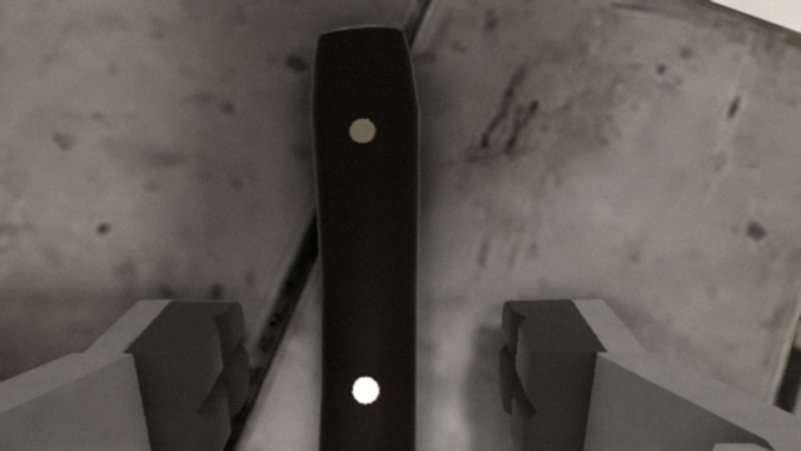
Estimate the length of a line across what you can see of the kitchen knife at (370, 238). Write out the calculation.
Real span ≈ 1.6 cm
Edge pixels: (317, 238), (419, 238)
Apparent span = 419 − 317 = 102 px
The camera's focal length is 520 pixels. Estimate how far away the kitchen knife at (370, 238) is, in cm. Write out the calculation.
Distance from the camera = focal length × real span ÷ apparent span = 520 × 1.6 ÷ 102 = 8.2 cm
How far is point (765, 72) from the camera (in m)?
0.097
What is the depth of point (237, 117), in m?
0.096
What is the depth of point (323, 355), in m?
0.081
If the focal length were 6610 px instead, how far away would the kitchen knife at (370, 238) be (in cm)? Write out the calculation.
Distance from the camera = focal length × real span ÷ apparent span = 6610 × 1.6 ÷ 102 = 103.7 cm
